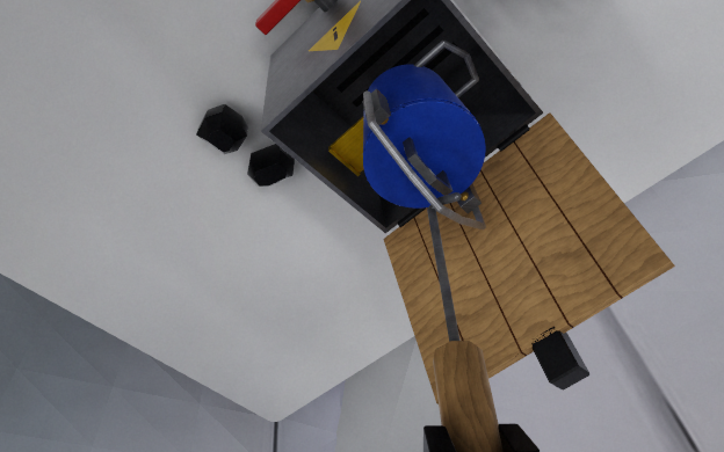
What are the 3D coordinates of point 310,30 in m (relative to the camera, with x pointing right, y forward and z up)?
(-0.036, 0.381, 0.136)

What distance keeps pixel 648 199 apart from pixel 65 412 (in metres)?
0.629

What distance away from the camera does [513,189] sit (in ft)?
1.073

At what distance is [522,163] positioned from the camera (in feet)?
1.084

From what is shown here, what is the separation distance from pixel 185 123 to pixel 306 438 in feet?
1.292

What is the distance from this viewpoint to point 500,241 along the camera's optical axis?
1.042 ft

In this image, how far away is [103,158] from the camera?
464 millimetres

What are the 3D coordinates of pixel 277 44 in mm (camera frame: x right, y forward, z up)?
(-64, 417, 138)

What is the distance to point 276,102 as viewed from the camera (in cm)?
33.7

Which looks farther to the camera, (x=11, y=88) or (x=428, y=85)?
(x=11, y=88)

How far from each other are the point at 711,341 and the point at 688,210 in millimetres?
125

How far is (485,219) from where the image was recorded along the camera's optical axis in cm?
33.1

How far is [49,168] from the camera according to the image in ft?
1.527

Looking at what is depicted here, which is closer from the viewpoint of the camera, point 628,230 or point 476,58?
point 628,230

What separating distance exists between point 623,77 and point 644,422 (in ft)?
0.888

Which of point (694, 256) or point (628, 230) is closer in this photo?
point (628, 230)

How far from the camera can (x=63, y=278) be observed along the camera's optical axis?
1.769 ft
